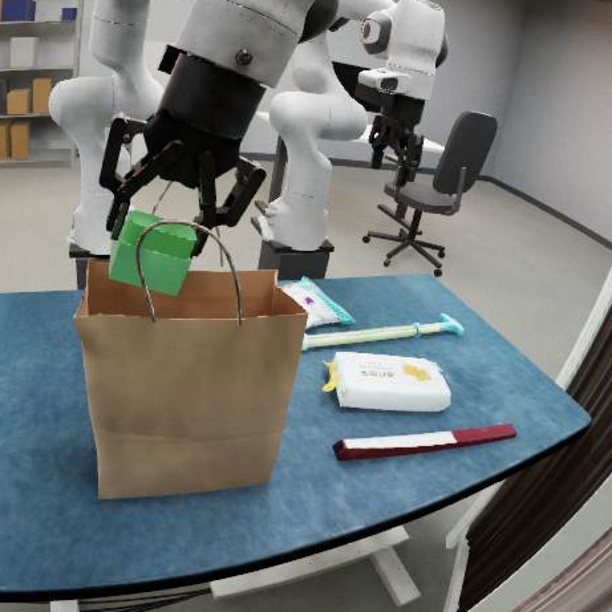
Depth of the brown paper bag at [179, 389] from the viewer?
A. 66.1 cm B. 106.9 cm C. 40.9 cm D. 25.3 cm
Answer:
C
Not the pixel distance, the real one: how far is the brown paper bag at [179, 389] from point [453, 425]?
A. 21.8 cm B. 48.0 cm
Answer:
B
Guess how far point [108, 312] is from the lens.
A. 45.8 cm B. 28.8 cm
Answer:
A
